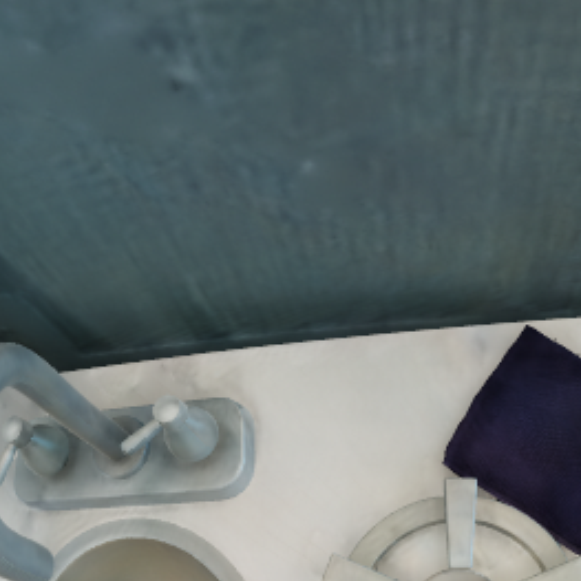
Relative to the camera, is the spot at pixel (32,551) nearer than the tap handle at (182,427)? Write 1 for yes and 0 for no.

1

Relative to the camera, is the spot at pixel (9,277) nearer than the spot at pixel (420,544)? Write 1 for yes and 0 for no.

0

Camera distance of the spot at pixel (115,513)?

34.1 cm.

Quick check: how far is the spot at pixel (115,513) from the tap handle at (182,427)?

8.4 cm.

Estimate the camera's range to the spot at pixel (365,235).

30.7 cm.

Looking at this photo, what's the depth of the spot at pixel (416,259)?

32.2 cm.

